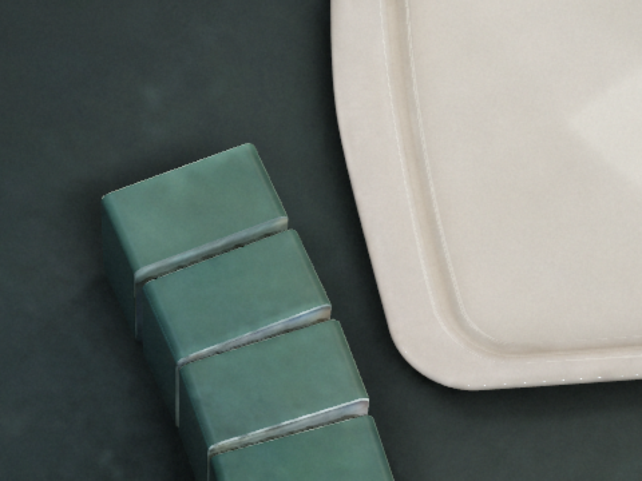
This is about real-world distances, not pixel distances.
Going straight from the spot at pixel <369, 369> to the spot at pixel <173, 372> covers 5.6 centimetres.
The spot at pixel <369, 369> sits 78.0 centimetres from the camera.
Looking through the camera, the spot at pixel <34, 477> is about 76.5 centimetres away.
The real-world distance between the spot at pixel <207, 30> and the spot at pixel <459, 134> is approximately 6.6 centimetres.
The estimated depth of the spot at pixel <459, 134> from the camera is 80.4 centimetres.
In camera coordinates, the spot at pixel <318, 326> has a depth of 74.1 centimetres.
